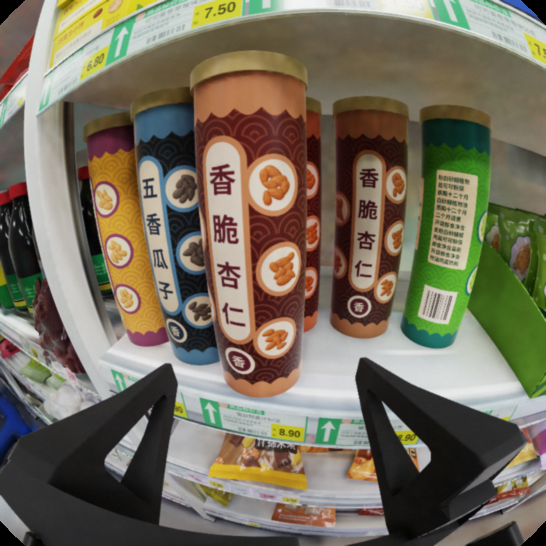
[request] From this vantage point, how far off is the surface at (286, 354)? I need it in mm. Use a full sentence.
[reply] The camera is separated from the surface at (286, 354) by 167 millimetres.
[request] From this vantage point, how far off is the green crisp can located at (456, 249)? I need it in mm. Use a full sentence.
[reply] The camera is separated from the green crisp can located at (456, 249) by 173 millimetres.
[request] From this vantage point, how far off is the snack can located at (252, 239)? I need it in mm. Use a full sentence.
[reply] The camera is separated from the snack can located at (252, 239) by 130 millimetres.
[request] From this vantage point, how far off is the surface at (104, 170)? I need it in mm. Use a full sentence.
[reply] The camera is separated from the surface at (104, 170) by 165 millimetres.
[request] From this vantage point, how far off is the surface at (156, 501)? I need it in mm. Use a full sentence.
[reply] The camera is separated from the surface at (156, 501) by 63 millimetres.
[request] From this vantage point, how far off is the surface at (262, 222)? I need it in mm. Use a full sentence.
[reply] The camera is separated from the surface at (262, 222) by 127 millimetres.
